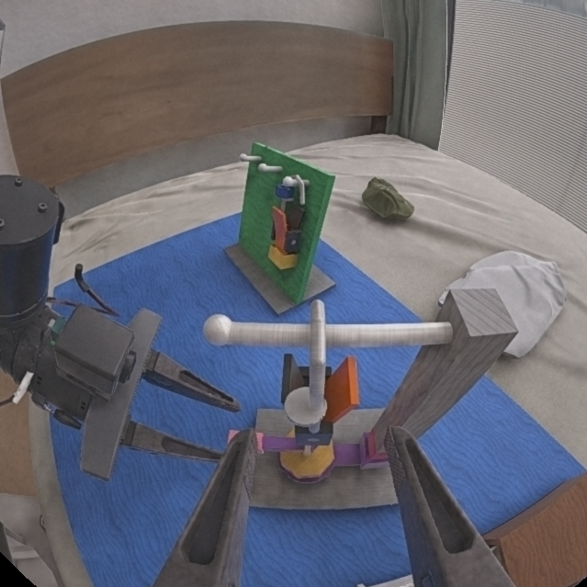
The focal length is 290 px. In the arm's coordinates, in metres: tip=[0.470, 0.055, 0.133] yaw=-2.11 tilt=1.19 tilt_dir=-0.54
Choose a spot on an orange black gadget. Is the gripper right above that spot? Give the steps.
Orange black gadget: pixel (291, 239)
Spot straight below the gripper: (311, 486)
Error right in the image ~ -0.023 m
Error up in the image ~ 0.245 m
Image right, in the arm's axes = (cos(yaw), sin(yaw)) = (cos(-2.11), sin(-2.11)) = (-0.513, -0.858)
Image up, in the arm's axes = (-sin(yaw), cos(yaw)) = (0.858, -0.513)
Move = error right * image right + error up * image up = -0.023 * (-0.513, -0.858) + 0.245 * (0.858, -0.513) = (0.222, -0.106) m
Goal = tip + move = (0.470, 0.055) + (0.222, -0.106) = (0.692, -0.051) m
Distance to move = sqrt(0.222**2 + (-0.106)**2) = 0.246 m
Lined up (within 0.02 m)? 0.246 >= 0.02, so no
